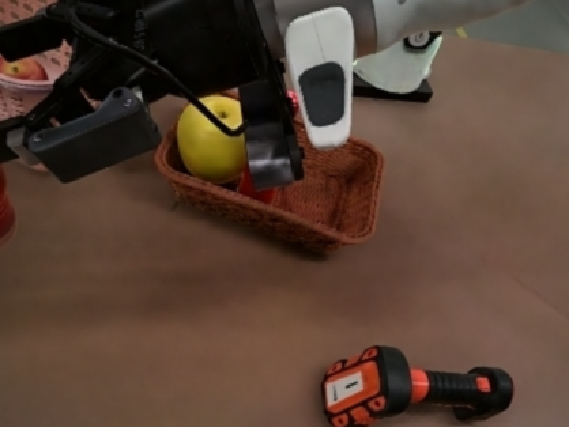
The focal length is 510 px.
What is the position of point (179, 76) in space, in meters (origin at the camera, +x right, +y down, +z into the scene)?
(-0.056, -0.072, 0.267)

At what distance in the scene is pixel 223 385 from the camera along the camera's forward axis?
0.551 metres

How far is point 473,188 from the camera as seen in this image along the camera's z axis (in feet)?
2.803

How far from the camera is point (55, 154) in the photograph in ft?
0.809

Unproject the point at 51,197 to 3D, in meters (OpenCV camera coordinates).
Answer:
(-0.290, -0.020, 0.633)

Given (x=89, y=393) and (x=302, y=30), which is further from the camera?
(x=89, y=393)

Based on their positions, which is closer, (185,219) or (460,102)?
(185,219)

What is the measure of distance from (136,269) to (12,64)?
305 millimetres

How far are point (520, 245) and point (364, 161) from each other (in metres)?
0.286

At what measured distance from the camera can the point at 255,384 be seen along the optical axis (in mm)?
561

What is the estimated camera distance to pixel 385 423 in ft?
1.880

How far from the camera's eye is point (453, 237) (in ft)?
2.540

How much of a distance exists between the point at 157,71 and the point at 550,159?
2.980 ft

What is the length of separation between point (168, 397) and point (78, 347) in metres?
0.108

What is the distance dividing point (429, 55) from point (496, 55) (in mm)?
364

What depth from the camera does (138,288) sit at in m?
0.591

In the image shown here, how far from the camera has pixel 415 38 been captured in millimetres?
828

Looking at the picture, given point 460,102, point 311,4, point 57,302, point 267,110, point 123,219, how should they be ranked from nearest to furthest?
point 311,4 < point 267,110 < point 57,302 < point 123,219 < point 460,102

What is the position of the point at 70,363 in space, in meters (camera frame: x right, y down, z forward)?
(-0.218, 0.153, 0.524)

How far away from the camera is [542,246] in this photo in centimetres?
81.3

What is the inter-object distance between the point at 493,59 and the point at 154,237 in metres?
0.893

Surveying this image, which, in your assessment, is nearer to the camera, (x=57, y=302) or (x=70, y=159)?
(x=70, y=159)

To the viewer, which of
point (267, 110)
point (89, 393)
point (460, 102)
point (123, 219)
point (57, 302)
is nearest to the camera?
point (267, 110)
